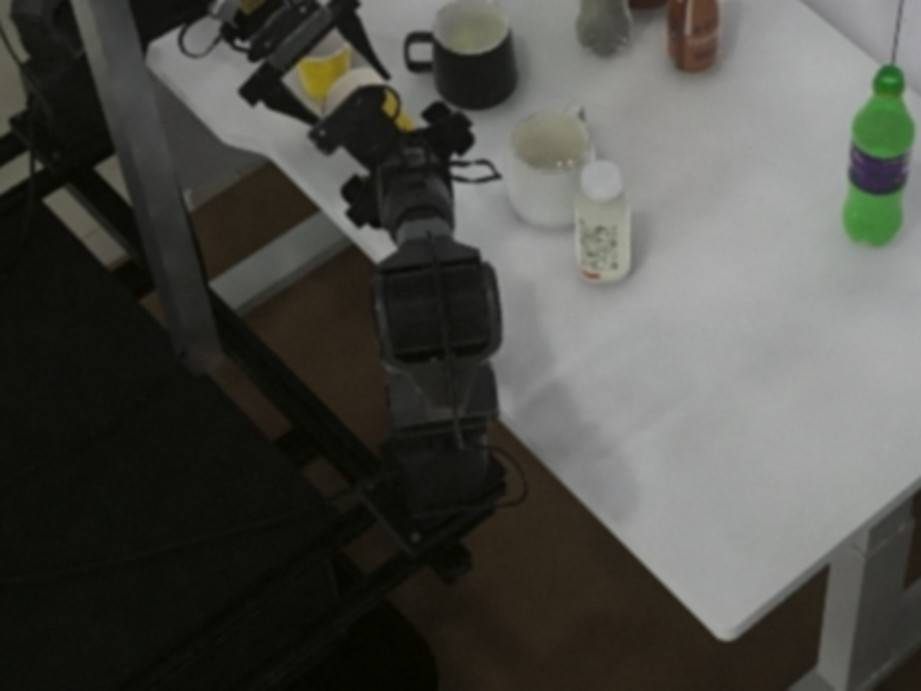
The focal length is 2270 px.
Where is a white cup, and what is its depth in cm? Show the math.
Pixel: (535, 142)
Edge pixels: (548, 227), (554, 111)
Size in pixels = sqrt((554 - 548)^2 + (227 - 111)^2) = 116 px
Real size ≈ 12.0 cm
Distance = focal length * real size / size in pixels = 2270 * 12.0 / 116 = 234.8 cm
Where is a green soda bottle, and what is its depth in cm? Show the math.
Pixel: (872, 194)
Edge pixels: (849, 152), (911, 159)
Size in pixels = sqrt((911 - 849)^2 + (159 - 152)^2) = 62 px
Real size ≈ 6.1 cm
Distance = focal length * real size / size in pixels = 2270 * 6.1 / 62 = 223.3 cm
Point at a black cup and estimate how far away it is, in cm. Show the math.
Pixel: (463, 77)
Edge pixels: (436, 14), (503, 102)
Size in pixels = sqrt((503 - 436)^2 + (102 - 14)^2) = 111 px
Real size ≈ 11.7 cm
Distance = focal length * real size / size in pixels = 2270 * 11.7 / 111 = 239.3 cm
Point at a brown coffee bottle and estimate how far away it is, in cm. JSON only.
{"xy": [691, 27], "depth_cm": 241.7}
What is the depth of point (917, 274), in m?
2.32
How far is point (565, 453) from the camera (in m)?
2.18
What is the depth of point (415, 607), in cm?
286.1
